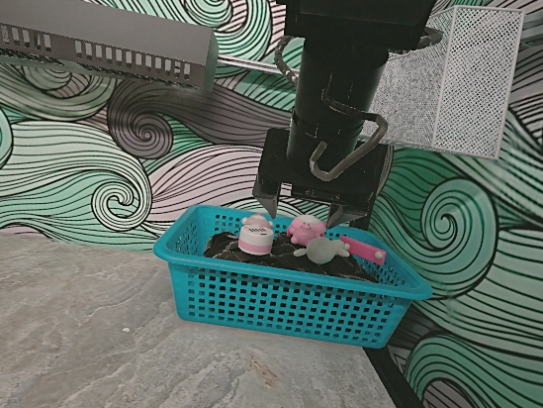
In camera coordinates, the spot at pixel 386,202 has a depth of 24 in.
The z-distance from the camera to the spot at pixel 77,406 is 11 in.
The white figurine @ 322,246 and the spot at pixel 328,14 differ in depth, and the closer of them is the spot at pixel 328,14.
